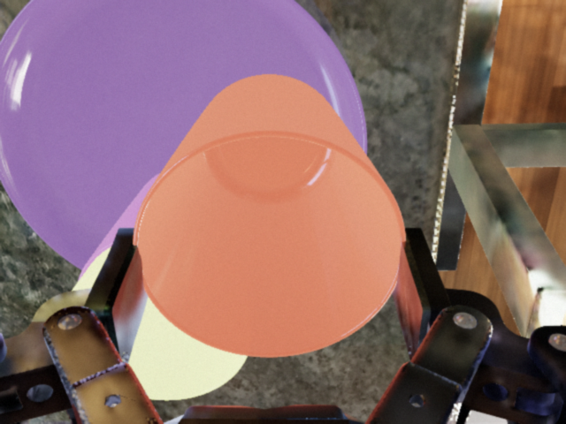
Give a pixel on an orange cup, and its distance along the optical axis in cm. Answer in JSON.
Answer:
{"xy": [320, 230], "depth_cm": 21.9}

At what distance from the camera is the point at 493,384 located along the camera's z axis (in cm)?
13.2

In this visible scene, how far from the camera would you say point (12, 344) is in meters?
0.130

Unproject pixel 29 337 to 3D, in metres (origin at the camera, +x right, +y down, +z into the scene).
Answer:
(-0.058, 0.029, 0.131)

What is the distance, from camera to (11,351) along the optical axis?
0.419 ft

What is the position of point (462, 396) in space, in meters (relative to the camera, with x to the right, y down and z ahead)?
(0.035, 0.036, 0.112)

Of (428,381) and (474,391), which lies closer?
(428,381)

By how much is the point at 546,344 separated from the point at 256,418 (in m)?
0.063

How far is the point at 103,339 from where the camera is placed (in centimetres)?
12.3

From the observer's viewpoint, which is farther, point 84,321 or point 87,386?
point 84,321

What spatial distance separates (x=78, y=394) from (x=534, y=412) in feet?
0.314

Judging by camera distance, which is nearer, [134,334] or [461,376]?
[461,376]

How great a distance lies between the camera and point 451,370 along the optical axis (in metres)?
0.115

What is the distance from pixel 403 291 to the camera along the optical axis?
0.156 metres

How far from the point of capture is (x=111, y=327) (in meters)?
0.138

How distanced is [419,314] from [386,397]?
38 mm

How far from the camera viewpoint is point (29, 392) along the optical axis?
0.127 m
